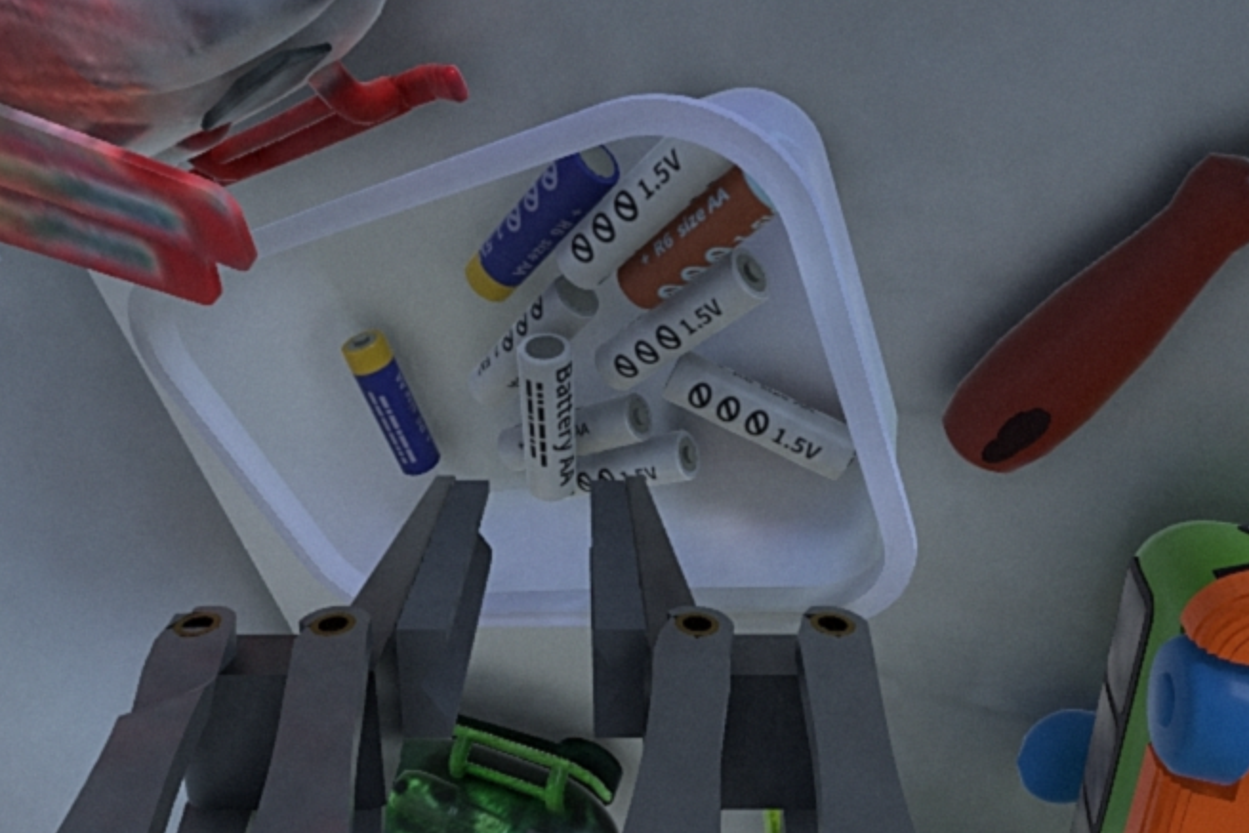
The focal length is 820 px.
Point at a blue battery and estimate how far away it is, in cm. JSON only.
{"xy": [544, 214], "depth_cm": 18.9}
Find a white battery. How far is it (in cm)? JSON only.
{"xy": [681, 317], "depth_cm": 19.3}
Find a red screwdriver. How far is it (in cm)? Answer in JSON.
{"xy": [1009, 420], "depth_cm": 16.8}
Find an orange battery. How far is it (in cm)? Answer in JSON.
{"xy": [649, 283], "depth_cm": 19.0}
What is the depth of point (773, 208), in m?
0.169
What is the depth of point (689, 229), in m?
0.178
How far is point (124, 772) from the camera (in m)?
0.084
